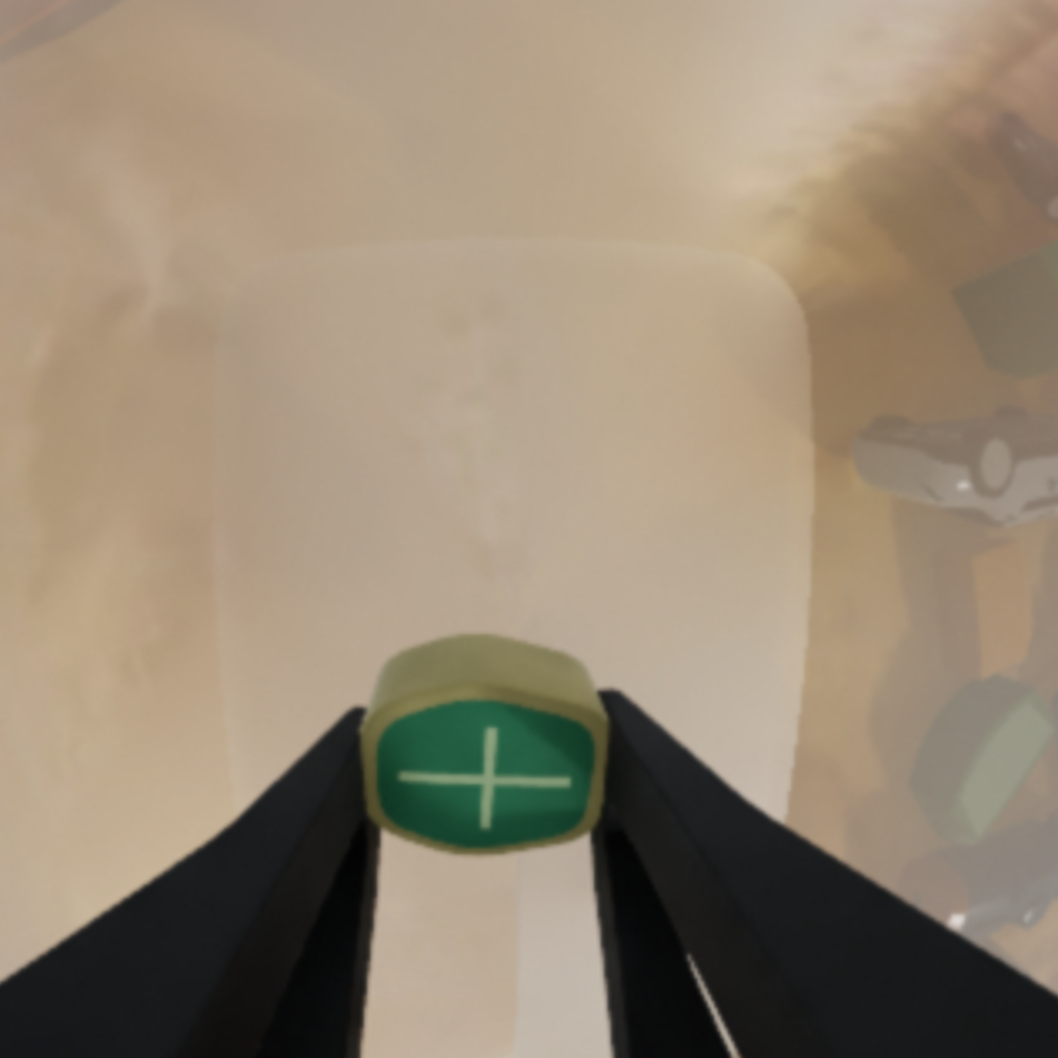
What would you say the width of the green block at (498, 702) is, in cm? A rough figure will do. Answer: 3 centimetres
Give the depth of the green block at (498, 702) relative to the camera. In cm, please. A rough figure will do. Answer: 7 centimetres
